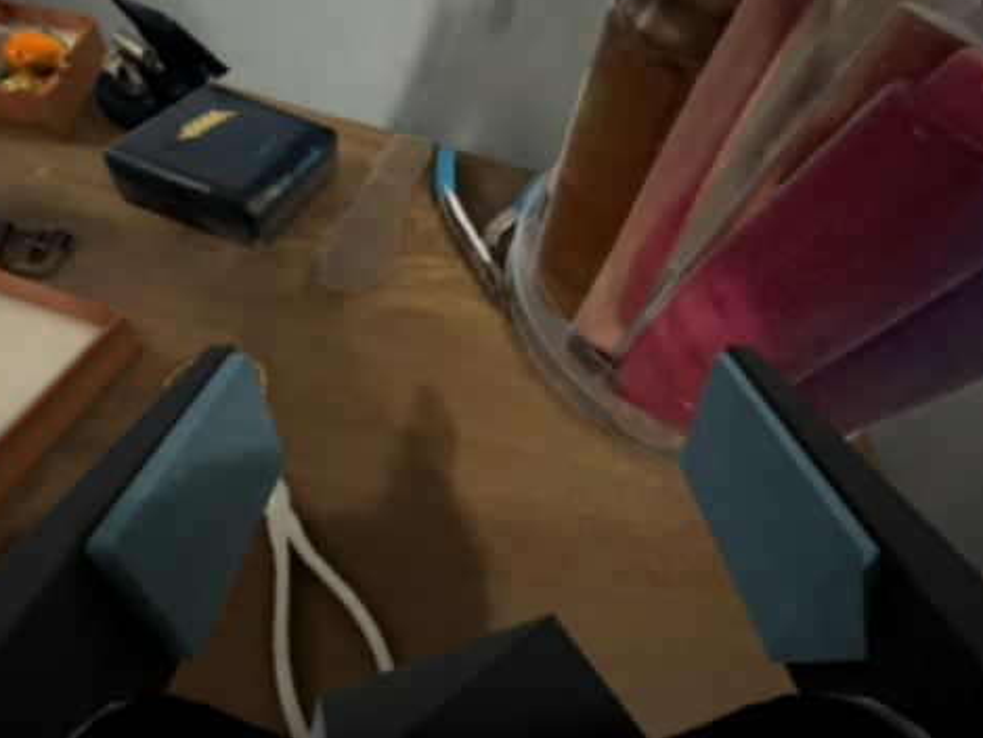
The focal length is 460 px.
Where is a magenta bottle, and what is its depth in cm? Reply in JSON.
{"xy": [795, 267], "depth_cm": 13.8}
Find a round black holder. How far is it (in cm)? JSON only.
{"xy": [149, 97], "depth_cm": 26.9}
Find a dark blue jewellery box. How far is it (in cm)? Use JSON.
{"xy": [250, 189], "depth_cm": 22.9}
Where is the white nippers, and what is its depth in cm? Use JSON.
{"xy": [279, 504], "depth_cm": 17.5}
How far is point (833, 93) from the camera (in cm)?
15.2
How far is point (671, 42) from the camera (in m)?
0.15
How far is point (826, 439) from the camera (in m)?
0.06
